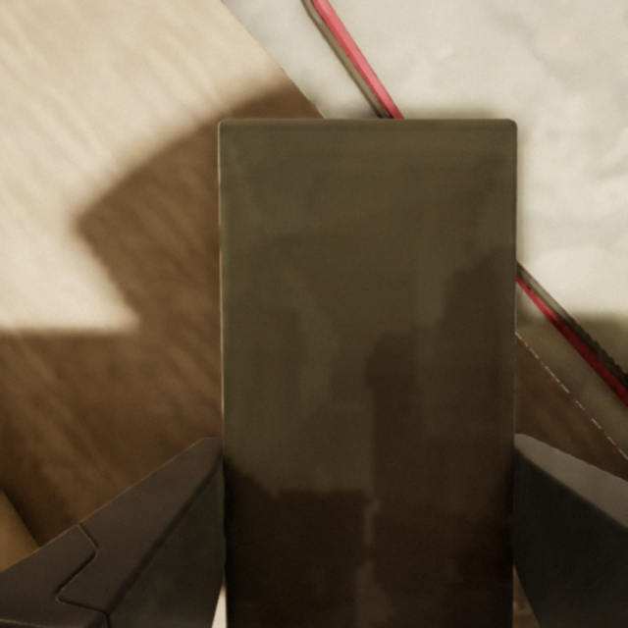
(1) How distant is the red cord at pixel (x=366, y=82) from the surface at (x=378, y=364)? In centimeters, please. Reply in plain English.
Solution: It's about 9.8 centimetres.
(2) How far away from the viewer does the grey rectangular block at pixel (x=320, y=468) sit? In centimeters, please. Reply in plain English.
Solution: It's about 9.7 centimetres away.
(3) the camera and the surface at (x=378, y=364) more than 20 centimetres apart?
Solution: No
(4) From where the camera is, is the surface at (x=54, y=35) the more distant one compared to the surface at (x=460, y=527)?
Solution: Yes
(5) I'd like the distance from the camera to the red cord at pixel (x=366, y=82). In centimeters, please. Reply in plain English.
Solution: Roughly 17.0 centimetres from the viewpoint.
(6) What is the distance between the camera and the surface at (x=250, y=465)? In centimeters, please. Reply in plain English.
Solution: I'd say 9.7 centimetres.
